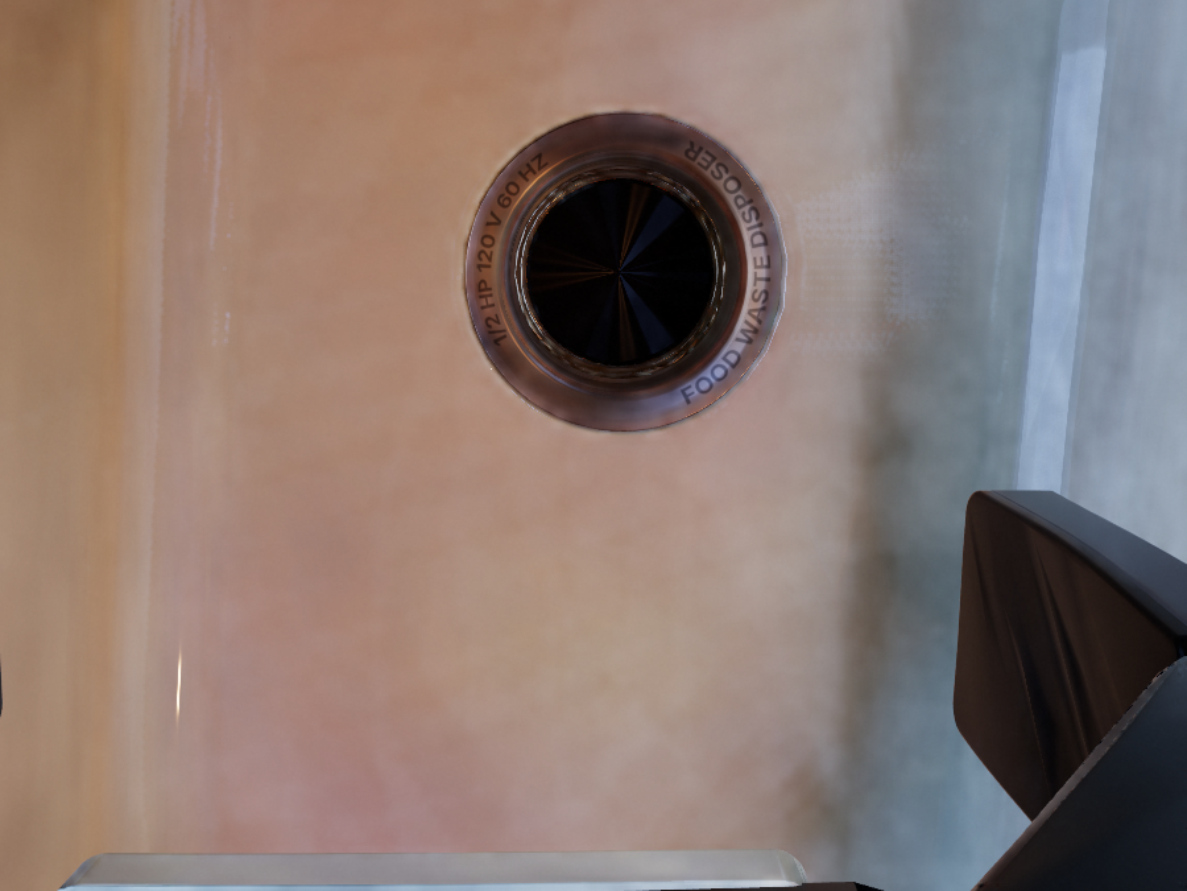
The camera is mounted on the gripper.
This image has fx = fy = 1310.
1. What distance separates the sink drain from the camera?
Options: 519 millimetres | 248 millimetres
519 millimetres
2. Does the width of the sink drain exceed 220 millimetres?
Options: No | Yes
No
